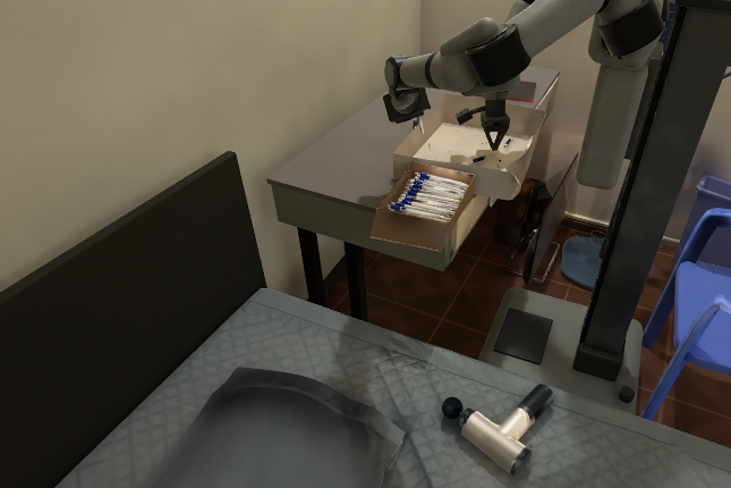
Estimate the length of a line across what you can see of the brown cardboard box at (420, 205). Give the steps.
Physical span ~ 18.2 cm
Endpoints: (385, 198), (461, 213)
Span in pixels = sqrt((461 - 385)**2 + (213 - 198)**2) = 77 px
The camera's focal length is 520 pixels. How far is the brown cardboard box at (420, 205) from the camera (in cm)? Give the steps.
Distance = focal length * physical span / span in pixels = 520 * 18.2 / 77 = 122.9 cm
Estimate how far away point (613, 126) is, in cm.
108.3
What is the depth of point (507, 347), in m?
1.60
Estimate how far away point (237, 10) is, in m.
1.23
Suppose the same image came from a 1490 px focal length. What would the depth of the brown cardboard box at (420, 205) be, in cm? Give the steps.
Distance = focal length * physical span / span in pixels = 1490 * 18.2 / 77 = 352.2 cm
